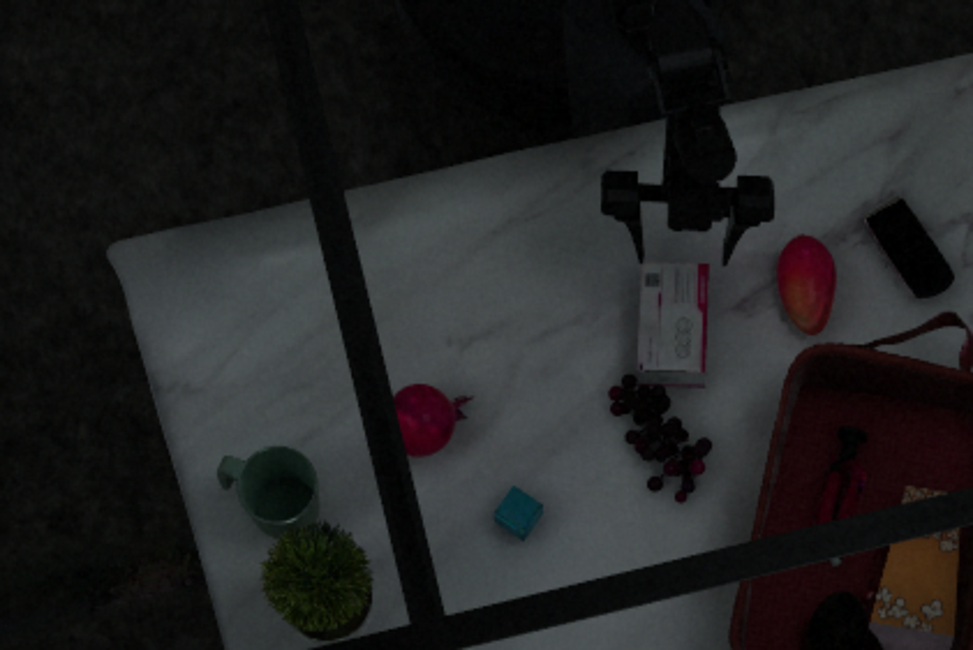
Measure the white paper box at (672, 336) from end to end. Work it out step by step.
Physical span ≈ 13.7 cm
Edges: (671, 385), (675, 263)
Span in the image = √((675 − 671)² + (385 − 263)²) = 122 px
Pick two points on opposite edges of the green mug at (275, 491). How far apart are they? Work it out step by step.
Physical span ≈ 8.9 cm
Edges: (240, 500), (318, 482)
Span in the image = √((318 − 240)² + (500 − 482)²) = 80 px
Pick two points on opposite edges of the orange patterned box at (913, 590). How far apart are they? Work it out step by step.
Physical span ≈ 8.5 cm
Edges: (878, 588), (956, 594)
Span in the image = √((956 − 878)² + (594 − 588)²) = 78 px
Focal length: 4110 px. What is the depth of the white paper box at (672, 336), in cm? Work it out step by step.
Depth = focal length × physical span / span in the image = 4110 × 13.7 / 122 = 461.5 cm
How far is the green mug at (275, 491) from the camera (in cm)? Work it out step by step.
Depth = focal length × physical span / span in the image = 4110 × 8.9 / 80 = 457.2 cm
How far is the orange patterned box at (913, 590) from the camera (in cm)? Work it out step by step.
Depth = focal length × physical span / span in the image = 4110 × 8.5 / 78 = 447.9 cm
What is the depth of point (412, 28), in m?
5.39
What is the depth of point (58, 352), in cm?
544.4
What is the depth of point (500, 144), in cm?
551.4
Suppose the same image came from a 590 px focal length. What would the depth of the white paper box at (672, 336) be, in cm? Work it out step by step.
Depth = focal length × physical span / span in the image = 590 × 13.7 / 122 = 66.3 cm
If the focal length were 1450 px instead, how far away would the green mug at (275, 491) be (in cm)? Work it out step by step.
Depth = focal length × physical span / span in the image = 1450 × 8.9 / 80 = 161.3 cm
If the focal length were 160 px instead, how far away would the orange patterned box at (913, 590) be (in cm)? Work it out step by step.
Depth = focal length × physical span / span in the image = 160 × 8.5 / 78 = 17.4 cm
